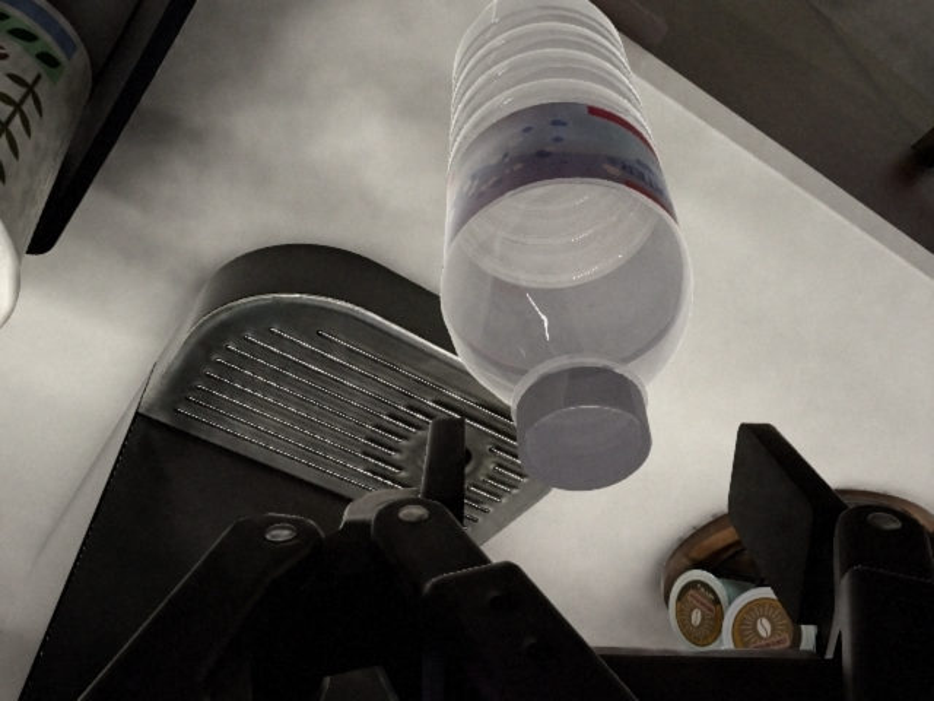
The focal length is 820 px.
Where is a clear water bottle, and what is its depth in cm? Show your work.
Position in the image: (572, 180)
Edge pixels: (446, 213), (675, 213)
Span in the image = 675 − 446 = 229 px
Actual span ≈ 5.8 cm
Distance from the camera = focal length × actual span ÷ span in the image = 820 × 5.8 ÷ 229 = 20.8 cm
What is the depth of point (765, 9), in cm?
72.9
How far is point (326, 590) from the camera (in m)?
0.112
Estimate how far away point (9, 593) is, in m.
0.587
